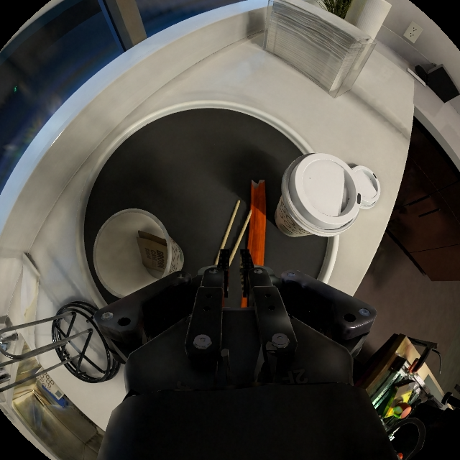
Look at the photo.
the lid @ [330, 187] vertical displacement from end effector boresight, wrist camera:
5.8 centimeters up
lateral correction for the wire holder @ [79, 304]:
left
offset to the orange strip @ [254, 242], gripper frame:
3.0 centimeters right, 3.0 centimeters down, 12.0 centimeters forward
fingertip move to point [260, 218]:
4.0 centimeters right, 0.3 centimeters up, 13.3 centimeters forward
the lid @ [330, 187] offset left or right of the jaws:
9.3 centimeters right
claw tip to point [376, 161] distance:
40.8 centimeters
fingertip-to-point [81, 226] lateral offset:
26.8 centimeters left
